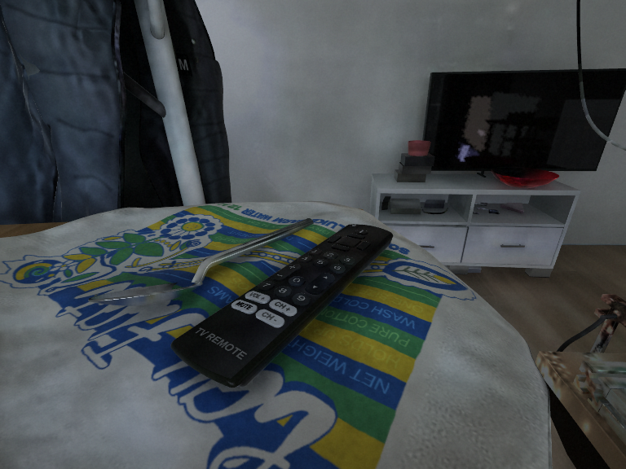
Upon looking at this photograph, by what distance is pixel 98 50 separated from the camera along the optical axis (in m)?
0.367

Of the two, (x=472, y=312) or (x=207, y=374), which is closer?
(x=207, y=374)

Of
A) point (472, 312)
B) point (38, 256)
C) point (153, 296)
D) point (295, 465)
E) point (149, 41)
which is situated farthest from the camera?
point (149, 41)

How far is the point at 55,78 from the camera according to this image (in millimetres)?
362

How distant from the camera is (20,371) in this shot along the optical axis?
0.120m

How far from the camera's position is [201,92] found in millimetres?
543

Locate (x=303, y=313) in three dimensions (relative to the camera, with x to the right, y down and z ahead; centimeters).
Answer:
(-0.4, 3.5, 13.1)

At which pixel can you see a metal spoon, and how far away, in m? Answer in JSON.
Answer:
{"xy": [147, 296], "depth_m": 0.132}

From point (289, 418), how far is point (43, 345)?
12.1 cm

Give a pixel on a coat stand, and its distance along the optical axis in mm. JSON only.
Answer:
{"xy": [180, 155], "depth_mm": 493}

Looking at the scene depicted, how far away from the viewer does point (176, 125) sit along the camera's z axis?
1.559 feet

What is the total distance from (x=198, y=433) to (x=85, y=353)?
64mm

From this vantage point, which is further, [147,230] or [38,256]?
[147,230]

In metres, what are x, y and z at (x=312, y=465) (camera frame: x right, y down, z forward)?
(0.000, 0.071, 0.092)

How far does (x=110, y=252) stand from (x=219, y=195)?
0.395 meters

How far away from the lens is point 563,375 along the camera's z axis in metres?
0.372

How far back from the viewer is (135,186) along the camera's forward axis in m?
0.632

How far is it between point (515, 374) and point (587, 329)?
0.394 meters

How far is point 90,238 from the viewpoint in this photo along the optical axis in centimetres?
24.7

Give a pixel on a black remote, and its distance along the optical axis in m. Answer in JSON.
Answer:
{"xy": [226, 351], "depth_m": 0.110}
